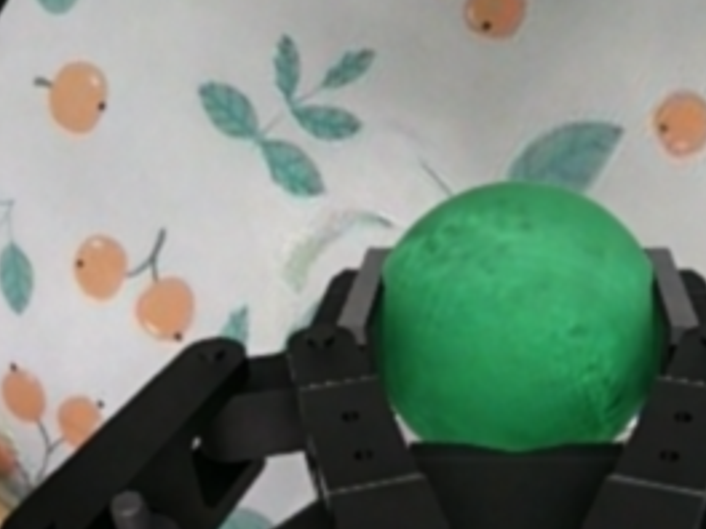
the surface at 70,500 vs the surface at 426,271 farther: surface at 426,271
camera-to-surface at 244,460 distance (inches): 5.8
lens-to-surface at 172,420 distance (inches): 5.0
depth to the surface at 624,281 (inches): 5.8
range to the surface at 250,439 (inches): 5.7
